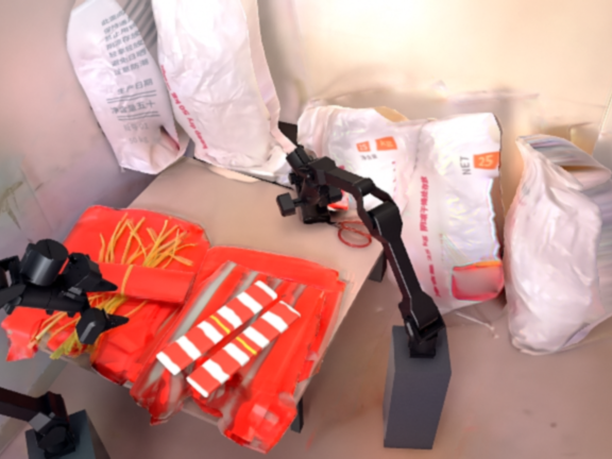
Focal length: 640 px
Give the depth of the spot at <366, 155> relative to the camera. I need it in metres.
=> 1.99
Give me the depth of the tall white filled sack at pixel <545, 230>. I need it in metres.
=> 1.88
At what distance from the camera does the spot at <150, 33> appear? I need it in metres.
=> 1.84
